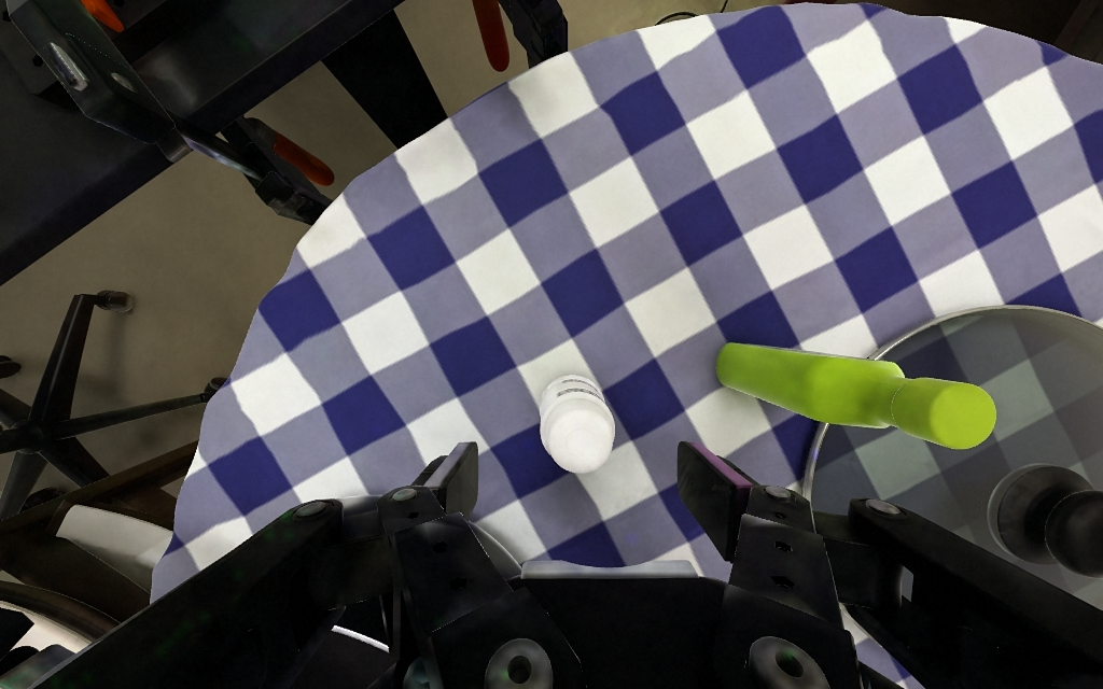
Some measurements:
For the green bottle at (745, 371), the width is 3 cm.
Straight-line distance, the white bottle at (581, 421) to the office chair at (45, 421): 143 cm.
